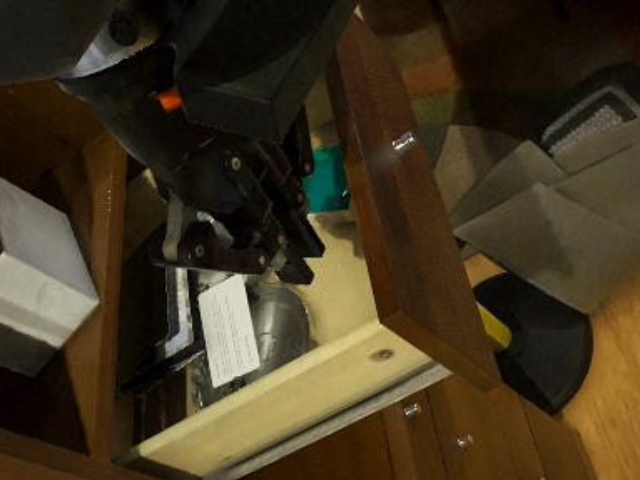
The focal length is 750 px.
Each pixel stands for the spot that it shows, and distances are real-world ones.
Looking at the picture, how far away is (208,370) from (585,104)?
4.316ft

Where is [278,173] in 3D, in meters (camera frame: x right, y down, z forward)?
(-0.022, -0.035, 0.387)

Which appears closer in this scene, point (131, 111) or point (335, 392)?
point (131, 111)

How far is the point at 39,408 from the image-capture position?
0.557 meters

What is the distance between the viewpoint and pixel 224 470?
56.2 centimetres

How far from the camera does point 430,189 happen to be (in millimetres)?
567

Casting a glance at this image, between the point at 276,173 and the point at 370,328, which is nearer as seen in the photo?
the point at 276,173

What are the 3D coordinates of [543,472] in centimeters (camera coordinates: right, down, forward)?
(34.6, 35.9, 115.2)

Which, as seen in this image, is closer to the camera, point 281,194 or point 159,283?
point 281,194

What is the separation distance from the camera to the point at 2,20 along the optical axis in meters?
0.145

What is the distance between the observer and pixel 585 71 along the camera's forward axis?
181.2 cm

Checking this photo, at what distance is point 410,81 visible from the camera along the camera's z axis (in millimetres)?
2207

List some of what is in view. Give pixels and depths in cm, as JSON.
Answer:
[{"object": "dark booklet", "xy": [154, 373], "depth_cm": 64.6}, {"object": "white card", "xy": [236, 345], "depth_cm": 62.3}, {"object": "white box", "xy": [42, 290], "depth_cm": 54.3}]

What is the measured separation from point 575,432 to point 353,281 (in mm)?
1016

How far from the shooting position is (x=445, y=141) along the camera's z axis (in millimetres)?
2000

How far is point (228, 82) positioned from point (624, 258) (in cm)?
135.3

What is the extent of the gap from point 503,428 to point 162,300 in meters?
0.659

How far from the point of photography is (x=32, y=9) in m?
0.145
